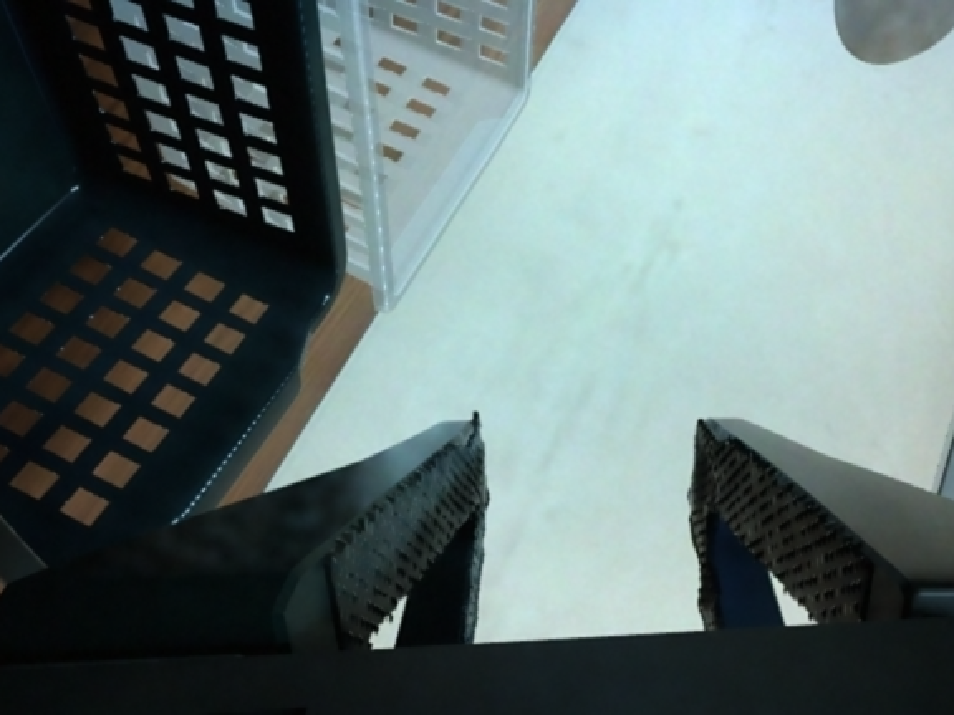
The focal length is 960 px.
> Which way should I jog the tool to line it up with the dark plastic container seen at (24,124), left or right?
left
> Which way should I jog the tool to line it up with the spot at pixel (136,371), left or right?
left
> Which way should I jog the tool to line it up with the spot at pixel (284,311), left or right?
left
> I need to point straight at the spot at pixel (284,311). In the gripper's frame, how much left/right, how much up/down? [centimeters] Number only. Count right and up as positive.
-9.4, -4.1
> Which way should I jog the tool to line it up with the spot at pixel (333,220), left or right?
left
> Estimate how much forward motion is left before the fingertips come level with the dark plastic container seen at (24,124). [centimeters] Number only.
14.4
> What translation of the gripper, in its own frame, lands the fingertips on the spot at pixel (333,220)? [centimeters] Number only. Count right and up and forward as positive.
-7.5, -1.1, 14.3
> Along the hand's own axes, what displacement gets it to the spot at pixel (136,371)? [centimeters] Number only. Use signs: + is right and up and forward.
-18.2, -9.7, 21.6
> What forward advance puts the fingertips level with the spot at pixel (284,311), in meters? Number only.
0.145
